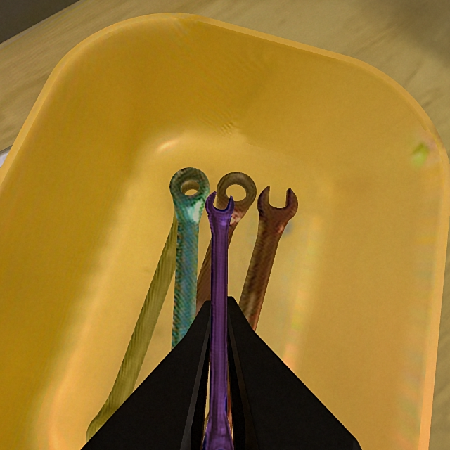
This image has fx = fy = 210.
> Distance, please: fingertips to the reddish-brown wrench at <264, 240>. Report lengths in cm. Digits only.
5
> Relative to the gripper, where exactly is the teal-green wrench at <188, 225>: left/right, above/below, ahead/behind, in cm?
left by 2, up by 4, forward by 3
